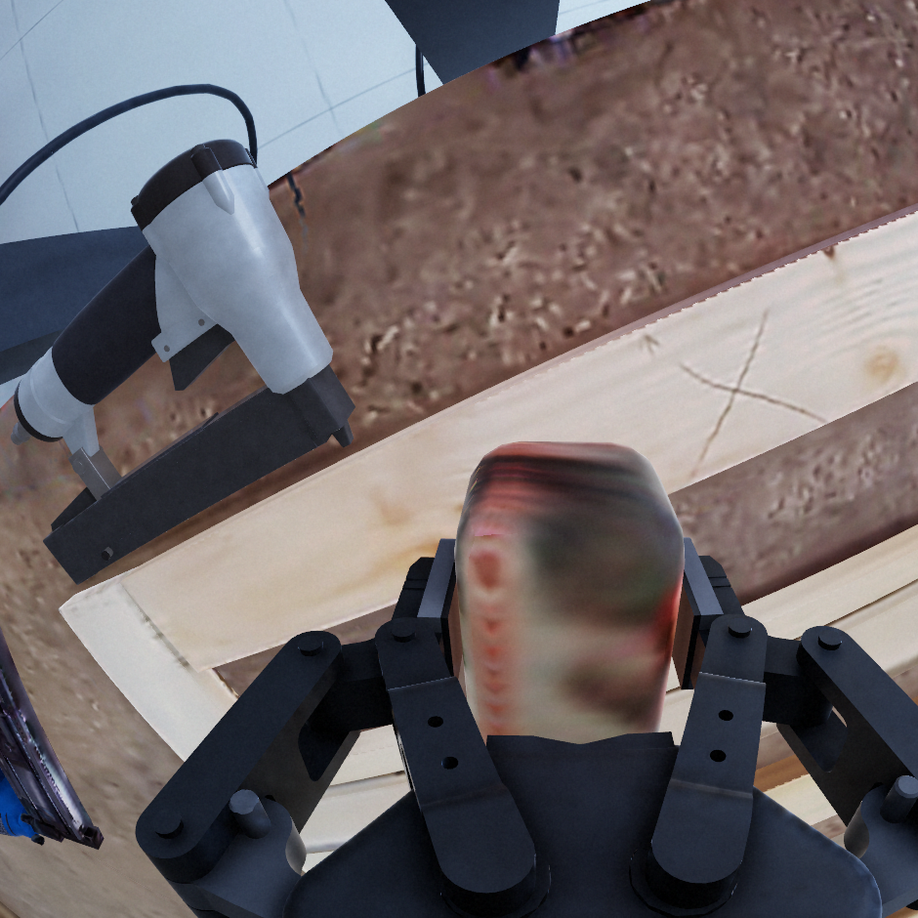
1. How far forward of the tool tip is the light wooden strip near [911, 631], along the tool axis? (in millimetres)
86 millimetres
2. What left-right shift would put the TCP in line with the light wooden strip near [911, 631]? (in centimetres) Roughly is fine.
right: 19 centimetres
